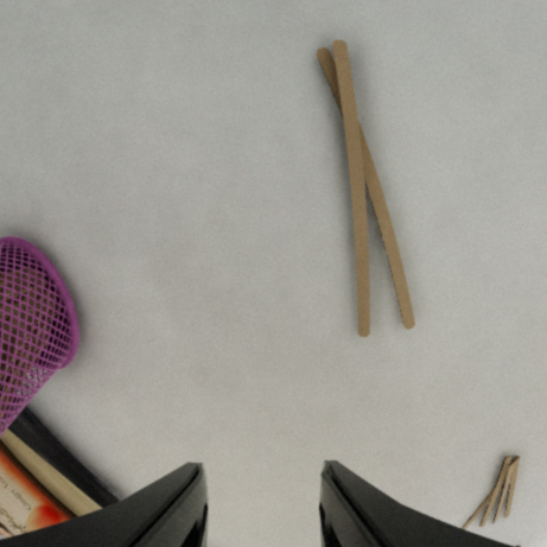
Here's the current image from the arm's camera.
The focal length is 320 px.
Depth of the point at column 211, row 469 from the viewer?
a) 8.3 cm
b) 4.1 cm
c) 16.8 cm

c

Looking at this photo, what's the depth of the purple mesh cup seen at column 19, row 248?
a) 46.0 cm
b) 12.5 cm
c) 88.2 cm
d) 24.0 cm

b

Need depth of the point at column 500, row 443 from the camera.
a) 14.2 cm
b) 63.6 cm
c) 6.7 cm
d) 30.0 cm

a

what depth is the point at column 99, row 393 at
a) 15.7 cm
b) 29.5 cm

a

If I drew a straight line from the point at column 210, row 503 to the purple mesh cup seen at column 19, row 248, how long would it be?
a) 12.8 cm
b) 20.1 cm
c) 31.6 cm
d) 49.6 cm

b

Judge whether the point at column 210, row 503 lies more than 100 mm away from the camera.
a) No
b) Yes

b

